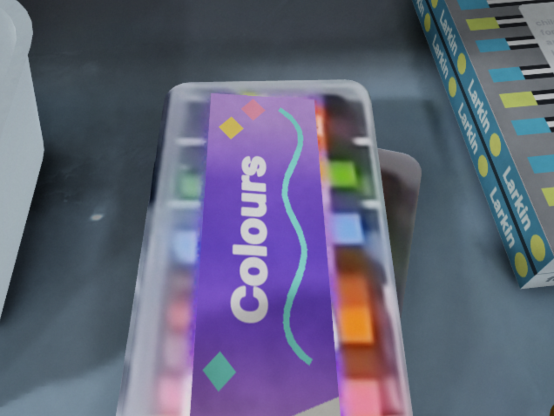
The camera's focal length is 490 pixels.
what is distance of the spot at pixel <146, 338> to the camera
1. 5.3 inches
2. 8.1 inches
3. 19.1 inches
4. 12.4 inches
1. 5.3 inches
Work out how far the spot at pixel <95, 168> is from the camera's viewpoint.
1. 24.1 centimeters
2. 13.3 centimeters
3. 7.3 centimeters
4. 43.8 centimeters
1. 24.1 centimeters
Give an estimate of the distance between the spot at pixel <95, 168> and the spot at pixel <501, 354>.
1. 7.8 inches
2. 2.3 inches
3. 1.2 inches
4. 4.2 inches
1. 7.8 inches
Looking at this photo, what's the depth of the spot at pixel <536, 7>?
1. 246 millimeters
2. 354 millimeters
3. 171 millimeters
1. 246 millimeters
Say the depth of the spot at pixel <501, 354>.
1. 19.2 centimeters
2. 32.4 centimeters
1. 19.2 centimeters
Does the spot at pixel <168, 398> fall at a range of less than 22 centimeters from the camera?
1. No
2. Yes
2. Yes
